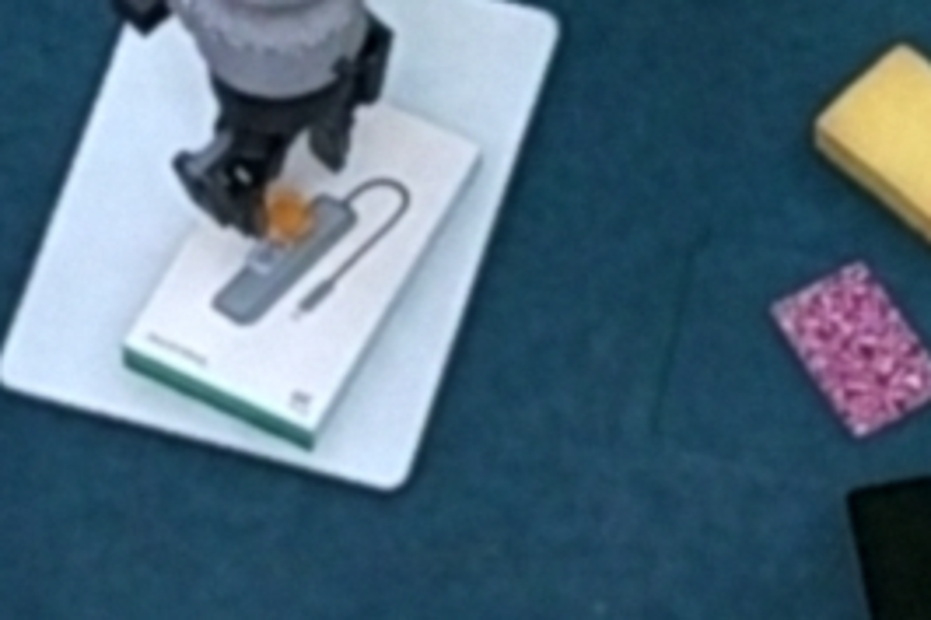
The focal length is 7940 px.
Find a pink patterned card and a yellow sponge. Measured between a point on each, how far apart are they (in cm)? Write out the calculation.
Pink patterned card: pixel (824, 327), depth ≈ 412.9 cm
Yellow sponge: pixel (922, 127), depth ≈ 416.3 cm
Difference across the image ≈ 11.5 cm
Depth difference = 416.3 − 412.9 = 3.4 cm
Distance = √(difference across the image² + depth difference²) = √(11.5² + 3.4²) = 12.0 cm
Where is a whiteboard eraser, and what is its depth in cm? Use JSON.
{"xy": [887, 537], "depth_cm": 403.6}
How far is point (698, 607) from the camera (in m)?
4.042
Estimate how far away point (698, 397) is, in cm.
410.9
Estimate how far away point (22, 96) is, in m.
4.216
